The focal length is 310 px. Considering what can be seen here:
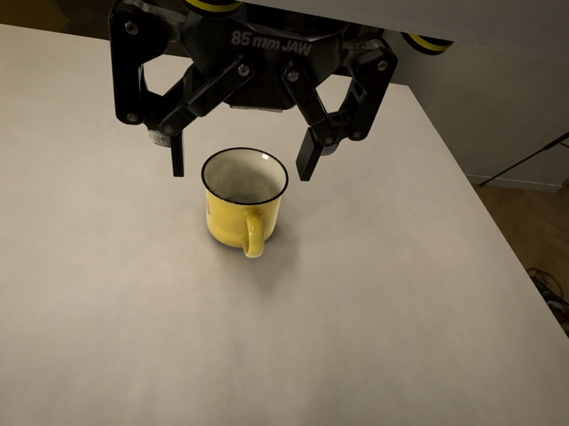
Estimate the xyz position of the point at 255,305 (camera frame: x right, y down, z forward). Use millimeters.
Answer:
(-31, 100, 337)

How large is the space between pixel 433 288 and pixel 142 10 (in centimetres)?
39.8

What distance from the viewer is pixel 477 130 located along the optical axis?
1.560m

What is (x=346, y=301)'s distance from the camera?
358 mm

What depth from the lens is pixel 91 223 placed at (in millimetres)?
373

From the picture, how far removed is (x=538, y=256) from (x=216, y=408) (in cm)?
176.7

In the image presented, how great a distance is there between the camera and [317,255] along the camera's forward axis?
39.6 cm

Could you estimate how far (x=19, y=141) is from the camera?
44.6cm

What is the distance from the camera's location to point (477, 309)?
1.246 ft

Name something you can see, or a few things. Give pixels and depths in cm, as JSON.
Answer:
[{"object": "cup", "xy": [236, 205], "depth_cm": 32.3}]

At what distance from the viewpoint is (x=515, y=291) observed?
40.8cm

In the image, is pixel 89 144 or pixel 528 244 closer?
pixel 89 144

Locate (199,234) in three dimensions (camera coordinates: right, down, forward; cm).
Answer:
(-10.5, 2.7, 38.8)

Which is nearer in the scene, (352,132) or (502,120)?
(352,132)

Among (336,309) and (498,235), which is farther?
(498,235)

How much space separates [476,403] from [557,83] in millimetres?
1666

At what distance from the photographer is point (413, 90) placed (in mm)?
1621

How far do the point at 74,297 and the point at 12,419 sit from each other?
10.3cm
